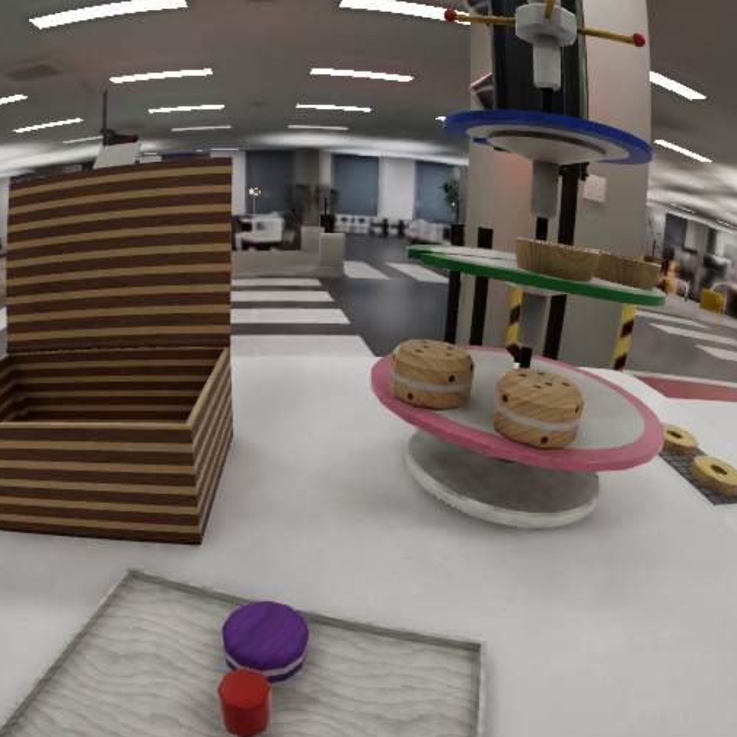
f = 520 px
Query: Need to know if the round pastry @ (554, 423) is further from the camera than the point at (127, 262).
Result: no
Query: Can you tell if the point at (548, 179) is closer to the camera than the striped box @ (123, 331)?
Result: yes
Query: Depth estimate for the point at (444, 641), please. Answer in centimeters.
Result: roughly 21.3 centimeters
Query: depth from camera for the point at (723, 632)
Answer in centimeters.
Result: roughly 23.2 centimeters
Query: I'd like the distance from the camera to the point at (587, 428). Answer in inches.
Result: roughly 12.3 inches
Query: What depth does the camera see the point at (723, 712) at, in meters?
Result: roughly 0.178 meters
